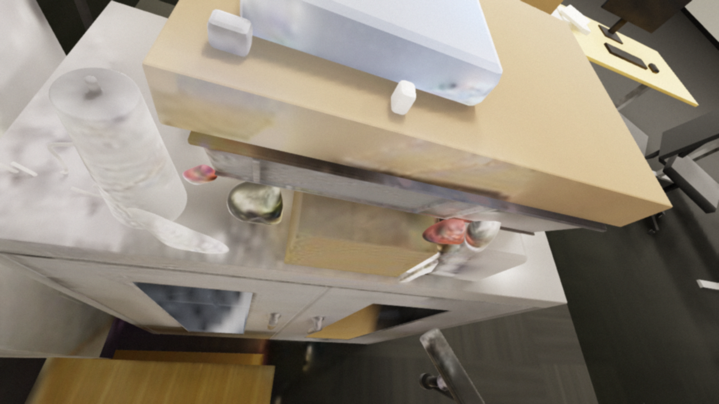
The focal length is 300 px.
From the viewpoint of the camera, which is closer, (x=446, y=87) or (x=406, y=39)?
(x=406, y=39)

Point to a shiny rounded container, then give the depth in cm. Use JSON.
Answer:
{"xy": [263, 200], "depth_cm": 39.0}

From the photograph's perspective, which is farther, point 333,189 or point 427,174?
point 333,189

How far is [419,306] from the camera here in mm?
622

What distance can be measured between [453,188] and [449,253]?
0.148m

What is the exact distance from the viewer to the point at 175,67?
177 millimetres

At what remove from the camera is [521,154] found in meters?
0.255

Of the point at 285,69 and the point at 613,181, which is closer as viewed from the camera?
the point at 285,69

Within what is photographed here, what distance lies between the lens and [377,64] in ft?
0.728

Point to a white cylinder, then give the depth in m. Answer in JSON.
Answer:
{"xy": [141, 178], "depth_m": 0.310}

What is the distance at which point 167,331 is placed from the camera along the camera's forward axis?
3.661 feet

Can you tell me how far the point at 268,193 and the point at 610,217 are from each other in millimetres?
395

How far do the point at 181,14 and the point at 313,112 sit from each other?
108mm

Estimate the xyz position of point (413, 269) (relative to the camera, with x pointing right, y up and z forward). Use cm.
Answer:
(8.3, -10.5, 46.4)

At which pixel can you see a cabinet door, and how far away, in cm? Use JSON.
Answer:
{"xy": [262, 318], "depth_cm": 79.9}

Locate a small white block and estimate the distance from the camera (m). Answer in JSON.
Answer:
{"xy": [229, 37], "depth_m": 0.185}

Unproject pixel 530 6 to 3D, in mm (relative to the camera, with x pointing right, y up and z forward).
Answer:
(253, 289, 443)

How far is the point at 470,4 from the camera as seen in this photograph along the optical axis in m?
0.268

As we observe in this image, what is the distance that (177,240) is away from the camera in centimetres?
34.5

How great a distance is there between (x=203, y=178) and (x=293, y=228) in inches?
4.73

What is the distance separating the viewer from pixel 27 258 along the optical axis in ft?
1.283
